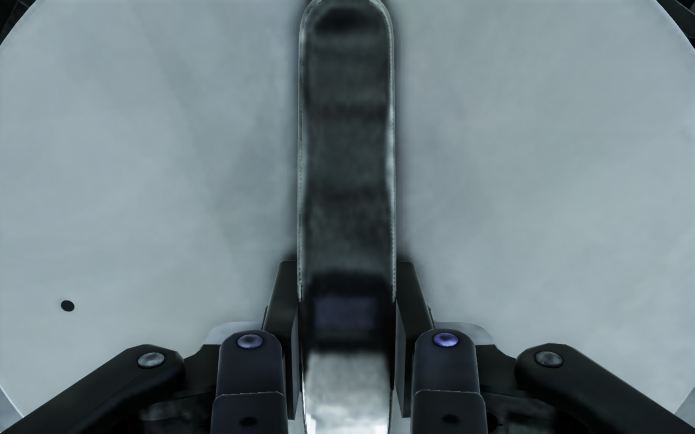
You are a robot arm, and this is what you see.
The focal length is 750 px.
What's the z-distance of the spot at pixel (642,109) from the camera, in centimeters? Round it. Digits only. 17
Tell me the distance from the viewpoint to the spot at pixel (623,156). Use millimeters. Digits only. 175
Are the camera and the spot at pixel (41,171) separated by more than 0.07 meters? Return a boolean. true
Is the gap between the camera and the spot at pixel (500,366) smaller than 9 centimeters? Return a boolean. false
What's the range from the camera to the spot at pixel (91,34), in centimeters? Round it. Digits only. 16
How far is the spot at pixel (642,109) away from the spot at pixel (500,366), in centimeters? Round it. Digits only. 7
